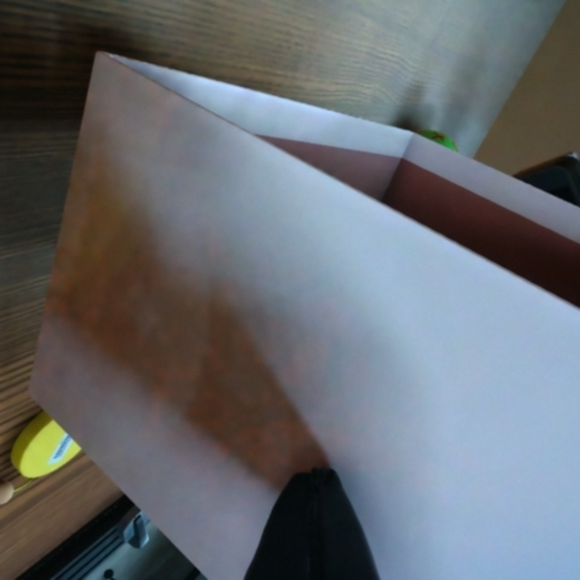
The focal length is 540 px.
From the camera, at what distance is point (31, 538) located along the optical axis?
0.361 metres

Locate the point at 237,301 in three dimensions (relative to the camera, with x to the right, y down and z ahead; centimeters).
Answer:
(-1.0, 0.2, 10.1)

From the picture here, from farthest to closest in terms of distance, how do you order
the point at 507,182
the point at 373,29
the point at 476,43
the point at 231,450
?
1. the point at 476,43
2. the point at 373,29
3. the point at 507,182
4. the point at 231,450

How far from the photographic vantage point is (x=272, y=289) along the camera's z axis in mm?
96

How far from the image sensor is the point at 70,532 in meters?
0.411

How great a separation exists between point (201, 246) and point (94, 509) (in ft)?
1.293

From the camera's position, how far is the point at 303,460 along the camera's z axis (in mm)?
99

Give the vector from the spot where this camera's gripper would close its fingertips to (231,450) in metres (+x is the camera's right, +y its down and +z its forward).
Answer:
(-0.016, -0.005, 0.014)

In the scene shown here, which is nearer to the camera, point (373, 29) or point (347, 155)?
point (347, 155)

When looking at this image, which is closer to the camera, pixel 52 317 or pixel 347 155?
pixel 52 317

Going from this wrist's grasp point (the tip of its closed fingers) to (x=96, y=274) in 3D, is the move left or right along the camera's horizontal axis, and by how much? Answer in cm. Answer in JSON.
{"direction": "left", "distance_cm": 4.9}

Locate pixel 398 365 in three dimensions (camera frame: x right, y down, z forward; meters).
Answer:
(0.017, 0.012, 0.085)

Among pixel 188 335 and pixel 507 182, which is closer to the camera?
pixel 188 335

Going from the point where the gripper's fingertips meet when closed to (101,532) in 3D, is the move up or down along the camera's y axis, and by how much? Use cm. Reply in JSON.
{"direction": "down", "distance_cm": 15.5}

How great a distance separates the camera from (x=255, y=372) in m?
0.102

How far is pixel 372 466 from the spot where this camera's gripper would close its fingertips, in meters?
0.013

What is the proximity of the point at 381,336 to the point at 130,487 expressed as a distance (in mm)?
80

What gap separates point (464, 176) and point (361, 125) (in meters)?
0.066

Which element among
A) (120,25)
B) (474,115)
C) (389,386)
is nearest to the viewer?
(389,386)

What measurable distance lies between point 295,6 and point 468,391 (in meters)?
0.236

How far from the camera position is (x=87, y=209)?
0.400ft

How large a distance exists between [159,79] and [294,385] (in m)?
0.081

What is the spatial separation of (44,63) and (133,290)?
0.098m

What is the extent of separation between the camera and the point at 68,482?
1.173 ft

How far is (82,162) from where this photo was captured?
0.121 m

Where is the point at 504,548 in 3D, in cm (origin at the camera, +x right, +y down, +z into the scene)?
(3.2, 3.9, 8.1)

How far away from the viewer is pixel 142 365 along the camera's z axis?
0.394 ft
